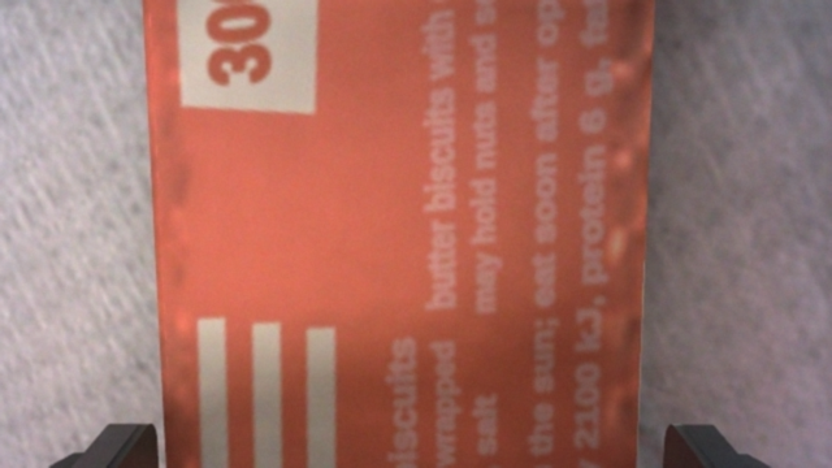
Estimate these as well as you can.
If I want the jaws centered on pixel (778, 76) vertically in the wrist view, how far up or down do I go? Tell me briefly. Approximately 67 millimetres up.
I'm teleoperating. How do I nudge the gripper in its own frame to get to pixel (741, 90)? Reply in plain English. Roughly 65 millimetres to the right, 64 millimetres up and 30 millimetres forward.
Does aligning the hand with pixel (741, 142) involve moving right? Yes
Pixel (778, 76) - right of the hand or not? Yes
